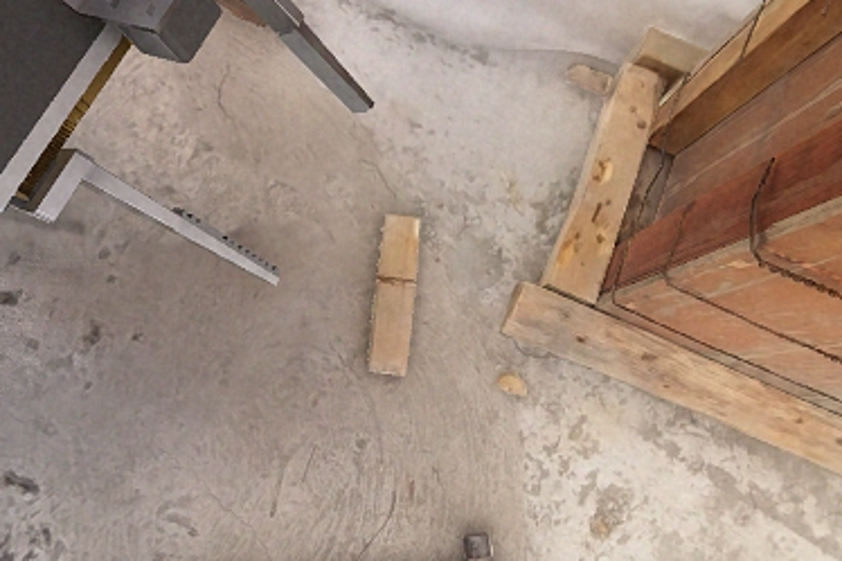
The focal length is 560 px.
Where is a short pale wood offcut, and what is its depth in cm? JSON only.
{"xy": [388, 327], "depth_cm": 55.0}
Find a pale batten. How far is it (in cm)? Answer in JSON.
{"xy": [577, 248], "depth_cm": 56.6}
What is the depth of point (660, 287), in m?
0.464
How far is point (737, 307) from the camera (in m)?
0.438
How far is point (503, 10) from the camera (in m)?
0.657
